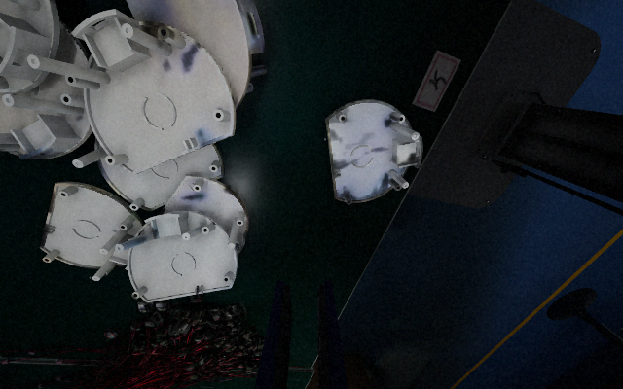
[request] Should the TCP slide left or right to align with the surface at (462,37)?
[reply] Right
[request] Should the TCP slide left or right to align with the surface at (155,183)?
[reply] Left
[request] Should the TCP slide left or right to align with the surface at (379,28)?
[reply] Right
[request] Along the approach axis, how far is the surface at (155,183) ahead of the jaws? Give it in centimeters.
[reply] Approx. 8.5 cm
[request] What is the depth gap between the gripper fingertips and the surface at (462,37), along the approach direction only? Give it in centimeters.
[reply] Approx. 12.0 cm
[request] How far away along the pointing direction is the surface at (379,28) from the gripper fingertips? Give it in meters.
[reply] Approx. 0.113 m
